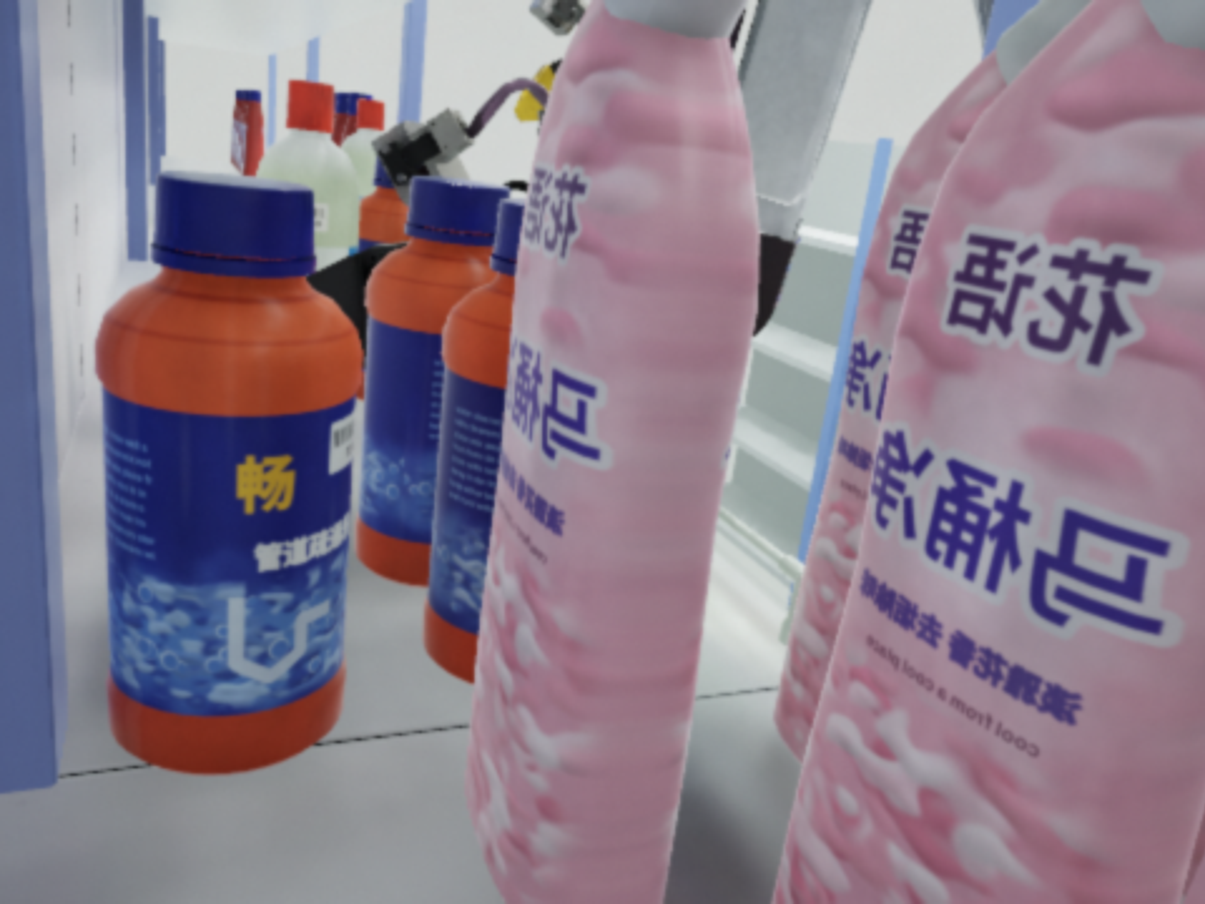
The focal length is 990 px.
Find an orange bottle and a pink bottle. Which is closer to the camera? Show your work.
Orange bottle: at (234, 315), depth ≈ 25.5 cm
Pink bottle: at (596, 277), depth ≈ 19.9 cm
Comparison: 19.9 < 25.5
Answer: pink bottle
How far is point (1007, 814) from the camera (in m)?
0.175
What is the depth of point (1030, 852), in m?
0.173
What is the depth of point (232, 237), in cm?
25.5
